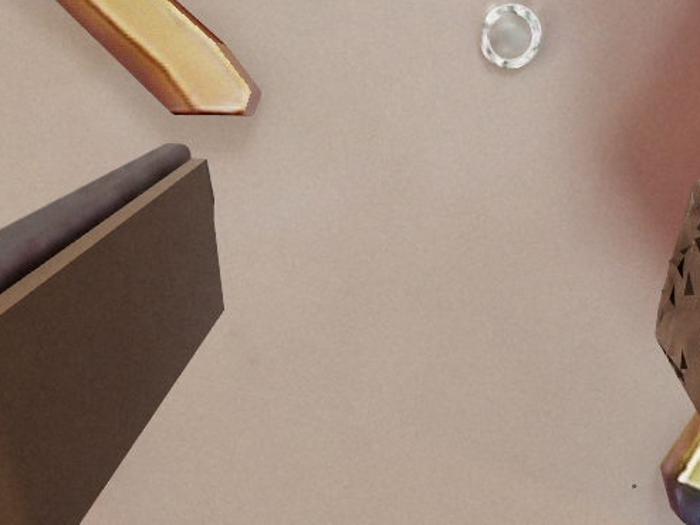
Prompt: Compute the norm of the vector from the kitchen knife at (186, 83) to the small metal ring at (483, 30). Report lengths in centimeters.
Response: 10.7 cm

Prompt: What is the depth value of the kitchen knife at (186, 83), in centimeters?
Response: 22.0 cm

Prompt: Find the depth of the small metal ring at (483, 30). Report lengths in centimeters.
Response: 21.1 cm

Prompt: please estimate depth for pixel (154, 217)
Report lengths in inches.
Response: 2.8 in

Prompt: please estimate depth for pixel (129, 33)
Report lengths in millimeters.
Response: 219 mm

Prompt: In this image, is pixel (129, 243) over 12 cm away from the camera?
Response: no

